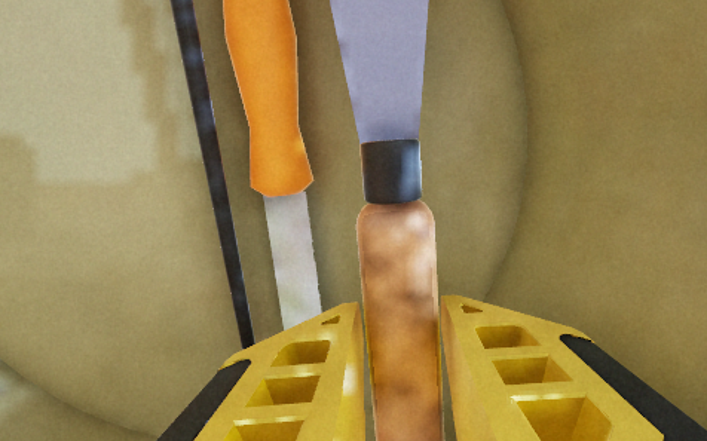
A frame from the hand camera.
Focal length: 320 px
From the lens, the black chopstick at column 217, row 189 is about 111 millimetres away.
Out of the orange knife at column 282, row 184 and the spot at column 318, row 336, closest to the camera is the spot at column 318, row 336.
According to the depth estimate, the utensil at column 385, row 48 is 75 millimetres from the camera.
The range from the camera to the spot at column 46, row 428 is 151 millimetres.
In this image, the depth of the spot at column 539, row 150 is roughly 110 millimetres.
